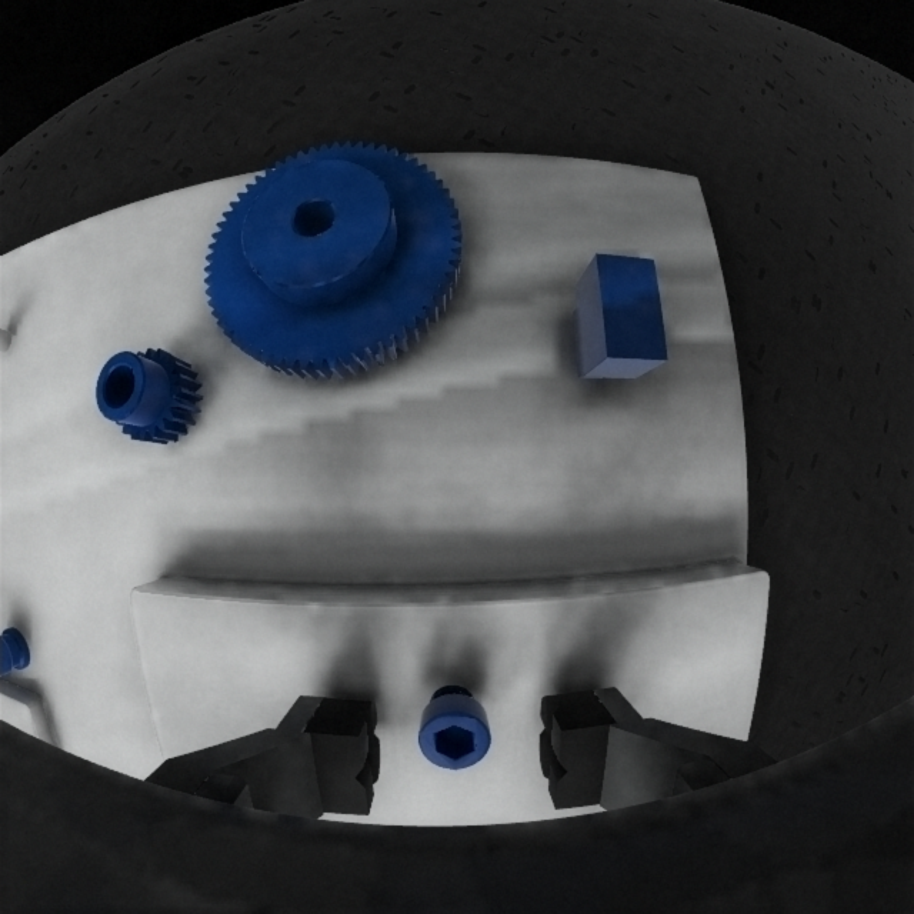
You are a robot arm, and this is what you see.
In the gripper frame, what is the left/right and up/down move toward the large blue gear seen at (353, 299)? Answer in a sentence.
Aligning the claw with the large blue gear seen at (353, 299) in the gripper's frame takes 23 mm left and 89 mm up.

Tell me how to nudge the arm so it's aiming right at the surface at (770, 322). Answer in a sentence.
95 mm right and 97 mm up should do it.

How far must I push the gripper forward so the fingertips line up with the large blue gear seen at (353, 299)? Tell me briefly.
6 mm more.

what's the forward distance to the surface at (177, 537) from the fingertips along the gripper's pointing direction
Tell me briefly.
Around 16 mm to go.

